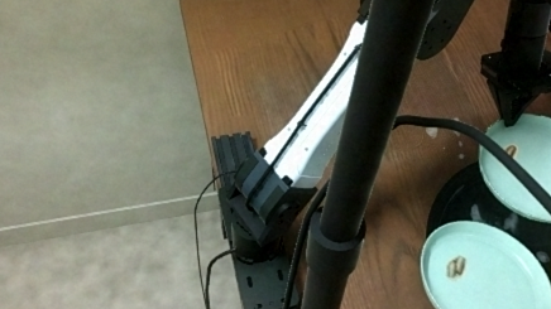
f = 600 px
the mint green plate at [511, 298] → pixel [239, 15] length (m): 0.698
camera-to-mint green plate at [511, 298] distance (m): 0.776
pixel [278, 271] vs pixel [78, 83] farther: pixel [78, 83]
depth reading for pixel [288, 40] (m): 1.108
